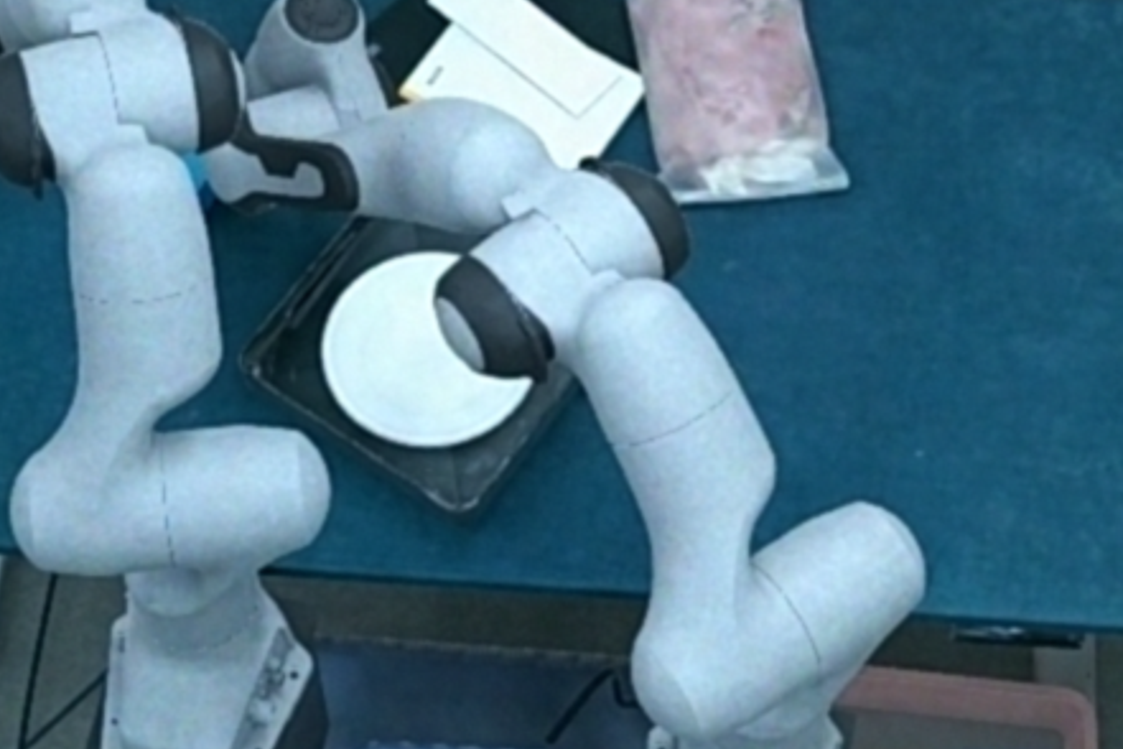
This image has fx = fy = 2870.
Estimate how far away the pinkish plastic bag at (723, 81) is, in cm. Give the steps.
Physical span ~ 17.9 cm
Opposite edges: (644, 96), (814, 66)
Span in pixels = sqrt((814 - 644)**2 + (96 - 66)**2) = 173 px
Depth = focal length * physical span / span in pixels = 2870 * 17.9 / 173 = 297.0 cm
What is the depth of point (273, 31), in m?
2.571
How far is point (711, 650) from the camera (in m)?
2.208
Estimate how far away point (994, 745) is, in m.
3.109
